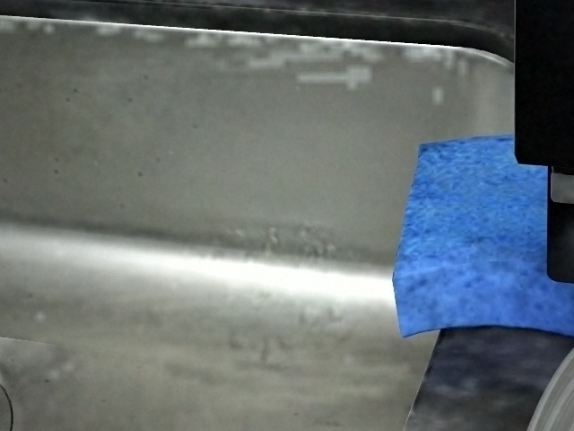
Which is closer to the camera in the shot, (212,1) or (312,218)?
(212,1)

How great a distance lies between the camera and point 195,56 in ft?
1.946

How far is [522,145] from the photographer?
297mm

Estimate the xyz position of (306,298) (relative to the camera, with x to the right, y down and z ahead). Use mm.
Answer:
(9, 37, 624)

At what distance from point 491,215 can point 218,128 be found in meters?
0.238

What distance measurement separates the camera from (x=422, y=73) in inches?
22.14

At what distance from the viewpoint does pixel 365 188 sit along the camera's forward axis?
601 millimetres

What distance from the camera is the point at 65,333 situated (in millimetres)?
639

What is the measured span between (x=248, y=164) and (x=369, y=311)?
83 millimetres

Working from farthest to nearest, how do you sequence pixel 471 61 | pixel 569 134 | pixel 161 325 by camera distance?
pixel 161 325 > pixel 471 61 > pixel 569 134

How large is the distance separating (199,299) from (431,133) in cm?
13.6

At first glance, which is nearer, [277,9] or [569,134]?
[569,134]

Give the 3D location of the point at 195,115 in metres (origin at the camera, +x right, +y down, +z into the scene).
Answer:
(-0.040, -0.043, 0.610)

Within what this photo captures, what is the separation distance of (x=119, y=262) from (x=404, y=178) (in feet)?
0.482

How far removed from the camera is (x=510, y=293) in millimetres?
378

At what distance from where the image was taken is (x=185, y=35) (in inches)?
23.19

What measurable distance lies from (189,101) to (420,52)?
108 mm

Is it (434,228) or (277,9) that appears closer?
(434,228)

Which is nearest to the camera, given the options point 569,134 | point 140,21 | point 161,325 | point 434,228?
point 569,134

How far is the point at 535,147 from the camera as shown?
0.296m

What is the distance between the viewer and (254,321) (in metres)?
0.625

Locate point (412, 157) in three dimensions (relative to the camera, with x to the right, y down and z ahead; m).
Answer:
(0.052, -0.024, 0.586)

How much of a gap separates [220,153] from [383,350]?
0.111 metres
